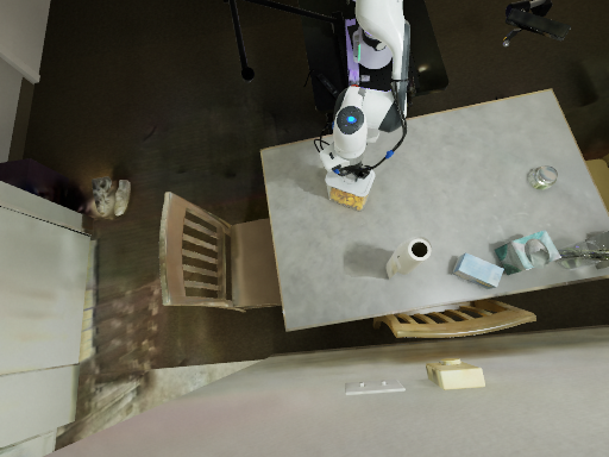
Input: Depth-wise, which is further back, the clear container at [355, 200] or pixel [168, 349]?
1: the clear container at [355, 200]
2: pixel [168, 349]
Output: 2
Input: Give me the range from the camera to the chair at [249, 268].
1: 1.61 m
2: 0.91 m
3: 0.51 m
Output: 1
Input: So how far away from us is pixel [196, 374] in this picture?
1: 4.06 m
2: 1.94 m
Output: 2
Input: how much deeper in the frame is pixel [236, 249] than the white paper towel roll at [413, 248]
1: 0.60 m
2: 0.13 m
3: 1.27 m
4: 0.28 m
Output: 1
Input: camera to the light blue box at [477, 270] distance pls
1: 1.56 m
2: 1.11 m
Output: 2
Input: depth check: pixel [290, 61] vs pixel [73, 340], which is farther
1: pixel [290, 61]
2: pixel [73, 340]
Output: 1
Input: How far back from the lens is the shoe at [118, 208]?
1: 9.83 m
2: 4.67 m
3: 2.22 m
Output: 3
